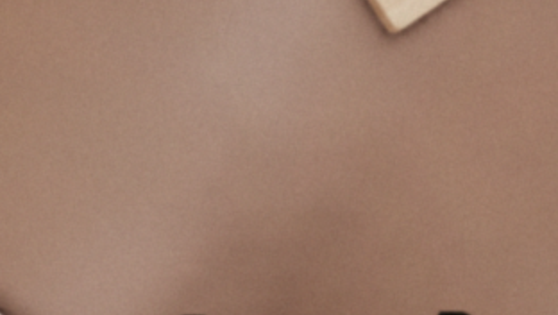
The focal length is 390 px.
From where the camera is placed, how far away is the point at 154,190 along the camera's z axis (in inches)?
12.95

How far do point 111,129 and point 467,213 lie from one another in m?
0.306

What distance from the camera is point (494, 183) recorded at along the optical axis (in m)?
0.337

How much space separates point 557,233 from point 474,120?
123 millimetres

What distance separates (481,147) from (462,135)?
0.020 metres

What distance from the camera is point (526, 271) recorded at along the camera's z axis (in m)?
0.348

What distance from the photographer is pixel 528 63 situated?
1.067 ft

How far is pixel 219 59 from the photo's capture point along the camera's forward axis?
31.7 centimetres

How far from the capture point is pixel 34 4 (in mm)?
306

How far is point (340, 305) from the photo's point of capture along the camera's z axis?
1.139ft

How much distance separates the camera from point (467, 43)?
32.1 centimetres

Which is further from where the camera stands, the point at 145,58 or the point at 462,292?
the point at 462,292

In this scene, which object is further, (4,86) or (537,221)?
(537,221)

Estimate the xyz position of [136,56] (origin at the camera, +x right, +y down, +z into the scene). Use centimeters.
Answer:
(-11.5, -8.2, 31.4)

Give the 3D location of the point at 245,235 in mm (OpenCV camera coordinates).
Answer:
(-28, 66, 336)

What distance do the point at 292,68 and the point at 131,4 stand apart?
0.453 feet

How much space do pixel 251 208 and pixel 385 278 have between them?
131 millimetres

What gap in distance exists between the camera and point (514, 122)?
0.331m

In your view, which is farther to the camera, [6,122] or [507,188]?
[507,188]

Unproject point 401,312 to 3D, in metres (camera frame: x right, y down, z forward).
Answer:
(0.106, 0.134, 0.350)

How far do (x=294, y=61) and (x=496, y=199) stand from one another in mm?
206
